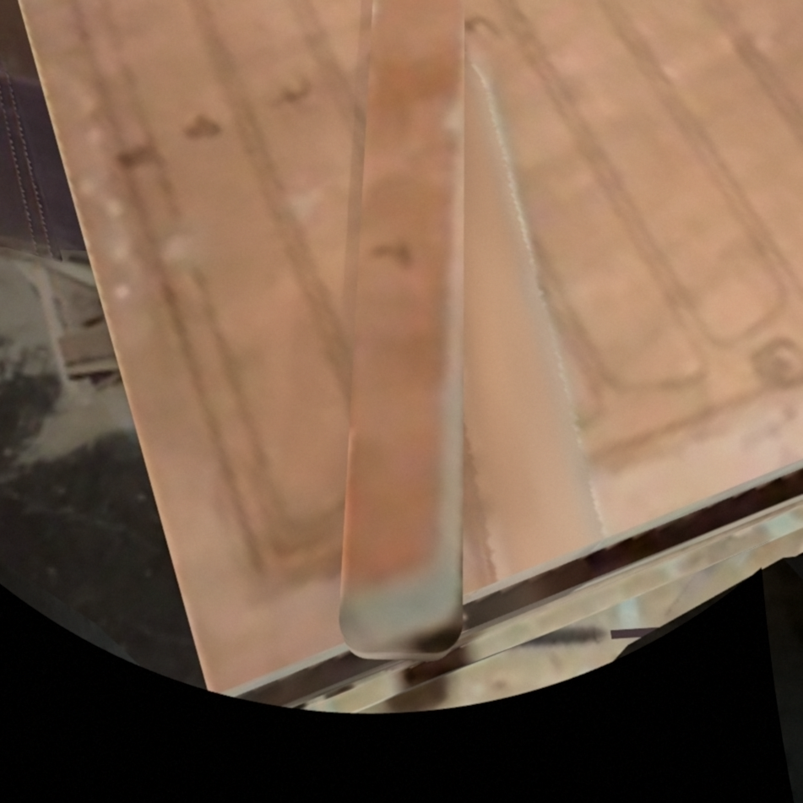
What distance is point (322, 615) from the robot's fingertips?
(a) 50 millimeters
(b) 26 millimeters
(a)
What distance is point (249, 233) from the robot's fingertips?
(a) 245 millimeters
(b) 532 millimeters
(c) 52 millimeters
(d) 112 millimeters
(d)
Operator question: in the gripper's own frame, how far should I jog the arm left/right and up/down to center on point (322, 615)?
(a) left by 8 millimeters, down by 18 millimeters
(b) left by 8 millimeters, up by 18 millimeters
(a)
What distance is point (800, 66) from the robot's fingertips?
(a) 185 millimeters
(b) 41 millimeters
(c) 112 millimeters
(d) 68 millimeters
(a)
